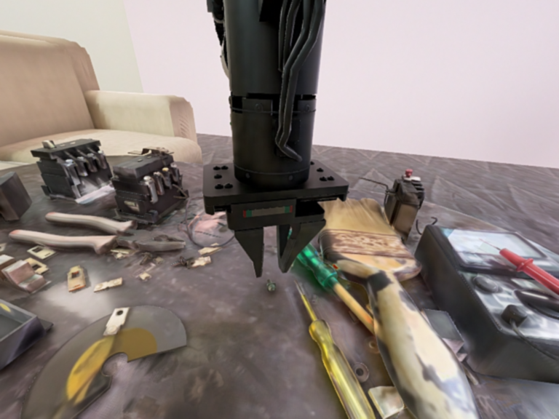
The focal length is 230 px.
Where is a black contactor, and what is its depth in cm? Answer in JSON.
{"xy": [82, 161], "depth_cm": 37.2}
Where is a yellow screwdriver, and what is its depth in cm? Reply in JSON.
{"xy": [354, 408], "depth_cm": 14.4}
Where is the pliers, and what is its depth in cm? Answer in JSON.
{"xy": [143, 238], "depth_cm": 28.6}
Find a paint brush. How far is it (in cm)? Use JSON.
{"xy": [351, 244], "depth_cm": 26.9}
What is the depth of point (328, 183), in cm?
16.5
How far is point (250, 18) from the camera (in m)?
0.113
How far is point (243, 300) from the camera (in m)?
0.228
